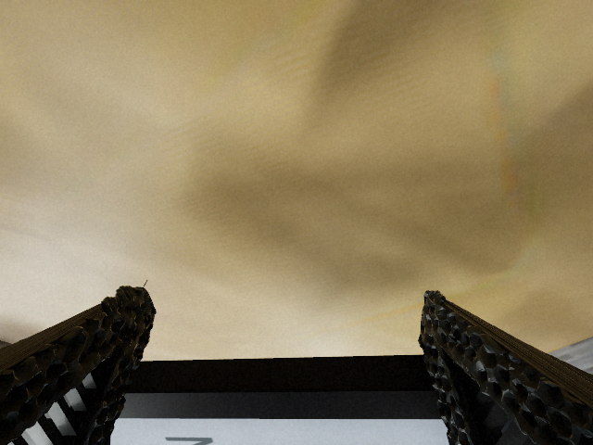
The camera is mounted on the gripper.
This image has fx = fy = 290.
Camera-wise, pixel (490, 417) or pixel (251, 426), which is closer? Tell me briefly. From the camera's viewpoint, the closer of pixel (490, 417) and pixel (251, 426) is pixel (490, 417).
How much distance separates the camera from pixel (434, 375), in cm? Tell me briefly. In camera coordinates, pixel (434, 375) has a depth of 8.9 cm.
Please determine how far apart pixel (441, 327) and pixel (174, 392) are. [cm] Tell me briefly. The actual distance between pixel (441, 327) and pixel (174, 392) is close to 9.2 cm.
